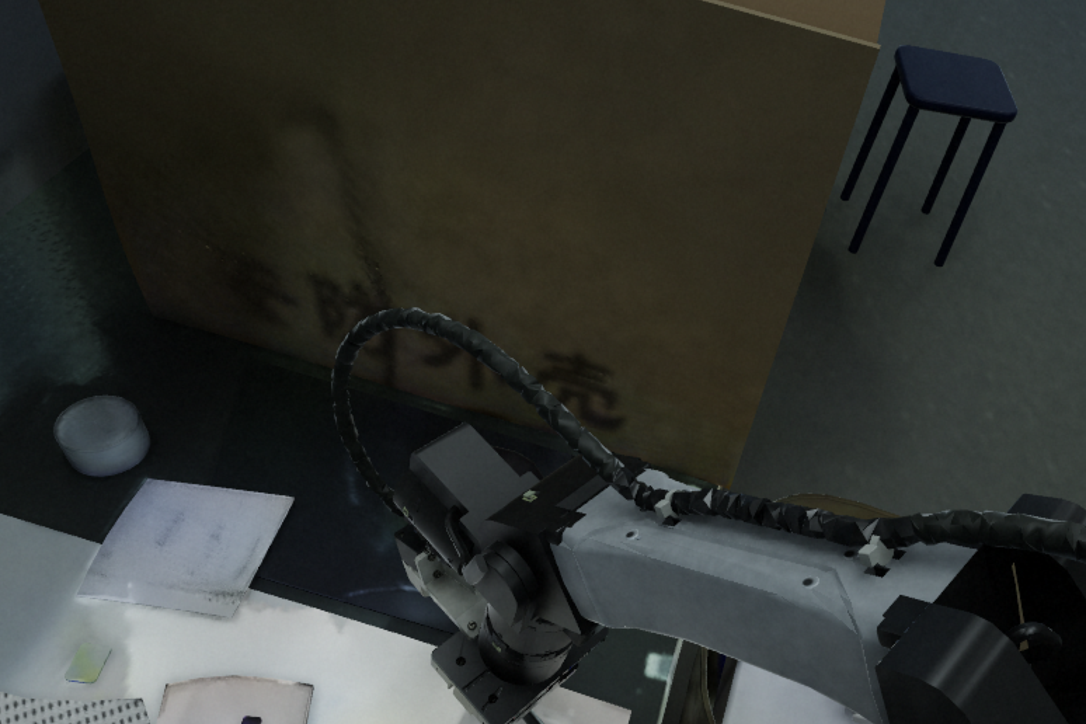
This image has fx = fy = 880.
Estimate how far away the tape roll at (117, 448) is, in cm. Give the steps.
Actual size ≈ 7.0 cm
Edges: (84, 399), (120, 472)
Apparent size = √((120 − 84)² + (472 − 399)²) = 81 px
Depth = focal length × actual size / apparent size = 880 × 7.0 / 81 = 76.0 cm
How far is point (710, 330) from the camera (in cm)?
70.8
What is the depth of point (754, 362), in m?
0.721
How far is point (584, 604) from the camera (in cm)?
39.1
